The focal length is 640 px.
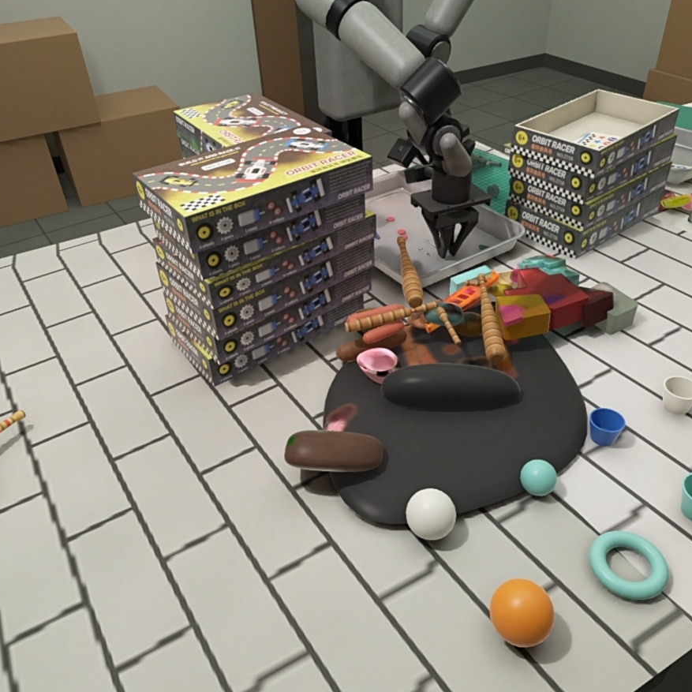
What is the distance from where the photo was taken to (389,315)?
774mm

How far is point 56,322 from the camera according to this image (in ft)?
2.977

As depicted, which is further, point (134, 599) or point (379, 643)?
point (134, 599)

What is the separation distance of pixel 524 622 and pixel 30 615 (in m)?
0.413

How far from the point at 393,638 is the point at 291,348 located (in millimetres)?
399

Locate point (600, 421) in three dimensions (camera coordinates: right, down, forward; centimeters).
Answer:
(27.4, 8.1, 69.3)

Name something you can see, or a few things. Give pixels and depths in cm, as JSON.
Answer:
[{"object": "off-white cup", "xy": [680, 389], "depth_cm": 72.2}, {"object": "black ellipsoid", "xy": [465, 383], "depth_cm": 68.8}]

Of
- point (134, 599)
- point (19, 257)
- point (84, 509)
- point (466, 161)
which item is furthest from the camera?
point (19, 257)

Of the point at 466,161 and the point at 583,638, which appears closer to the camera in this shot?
the point at 583,638

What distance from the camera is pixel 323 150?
73.2cm

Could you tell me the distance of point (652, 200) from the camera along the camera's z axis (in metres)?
1.051

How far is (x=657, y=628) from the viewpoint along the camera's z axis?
20.69 inches

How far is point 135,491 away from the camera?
2.173 ft

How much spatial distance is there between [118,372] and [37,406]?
9.9 cm

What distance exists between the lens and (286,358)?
82.1cm

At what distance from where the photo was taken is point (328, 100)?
1302 mm

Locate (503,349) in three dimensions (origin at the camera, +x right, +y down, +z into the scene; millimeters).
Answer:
(184, 3, 753)

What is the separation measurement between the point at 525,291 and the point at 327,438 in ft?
1.176
